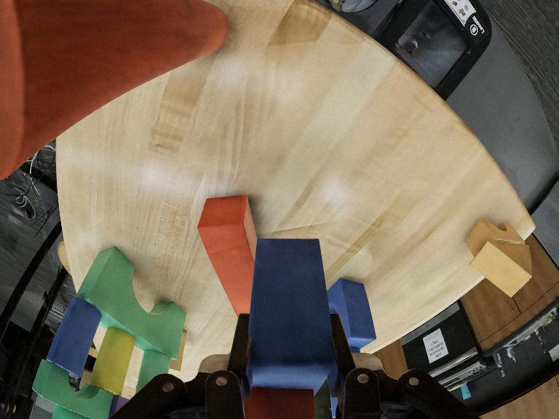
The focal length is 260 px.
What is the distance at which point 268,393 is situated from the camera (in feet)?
0.356

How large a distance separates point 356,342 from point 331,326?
0.166 m

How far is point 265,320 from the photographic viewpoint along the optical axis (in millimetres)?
106

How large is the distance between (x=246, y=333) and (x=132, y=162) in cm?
17.0

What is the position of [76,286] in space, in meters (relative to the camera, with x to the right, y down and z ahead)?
(-0.337, 0.127, 0.316)

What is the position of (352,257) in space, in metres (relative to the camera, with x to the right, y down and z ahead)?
(0.079, 0.052, 0.264)

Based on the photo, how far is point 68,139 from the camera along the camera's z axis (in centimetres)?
17.0

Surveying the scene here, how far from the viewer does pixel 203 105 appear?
6.49 inches

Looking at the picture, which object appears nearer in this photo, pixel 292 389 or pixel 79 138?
pixel 292 389

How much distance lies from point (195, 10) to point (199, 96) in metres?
0.090

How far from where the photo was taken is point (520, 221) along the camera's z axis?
0.241 m

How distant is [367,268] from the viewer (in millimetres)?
276

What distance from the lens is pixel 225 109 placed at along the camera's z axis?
16.7 cm

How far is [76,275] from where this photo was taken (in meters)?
0.296

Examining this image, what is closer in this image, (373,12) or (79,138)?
(79,138)

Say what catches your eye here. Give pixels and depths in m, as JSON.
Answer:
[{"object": "yellow cylinder", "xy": [116, 338], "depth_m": 0.216}, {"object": "small green arch block", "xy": [94, 401], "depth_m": 0.151}, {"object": "blue cylinder", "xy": [82, 316], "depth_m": 0.181}, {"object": "blue block", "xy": [274, 322], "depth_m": 0.105}, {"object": "large green arch block", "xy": [102, 281], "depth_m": 0.217}, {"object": "wooden arch block", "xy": [479, 238], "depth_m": 0.229}]

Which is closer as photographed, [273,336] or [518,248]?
[273,336]

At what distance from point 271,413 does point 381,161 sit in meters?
0.191
